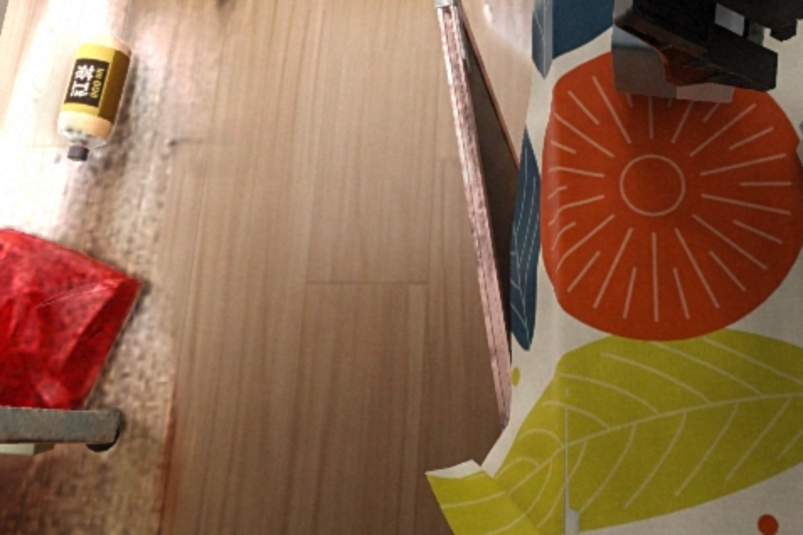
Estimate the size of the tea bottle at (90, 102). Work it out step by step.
Physical size: about 21.7 cm
Edge pixels: (76, 161), (108, 35)
Apparent size = sqrt((108 - 76)^2 + (161 - 35)^2) = 130 px
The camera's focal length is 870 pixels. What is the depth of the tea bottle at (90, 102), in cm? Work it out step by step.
Distance = focal length * physical size / apparent size = 870 * 21.7 / 130 = 145.2 cm
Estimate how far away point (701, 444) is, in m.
0.50
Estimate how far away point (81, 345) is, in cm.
133.7
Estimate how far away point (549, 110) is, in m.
0.61
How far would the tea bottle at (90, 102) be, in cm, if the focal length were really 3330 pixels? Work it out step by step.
Distance = focal length * physical size / apparent size = 3330 * 21.7 / 130 = 555.9 cm
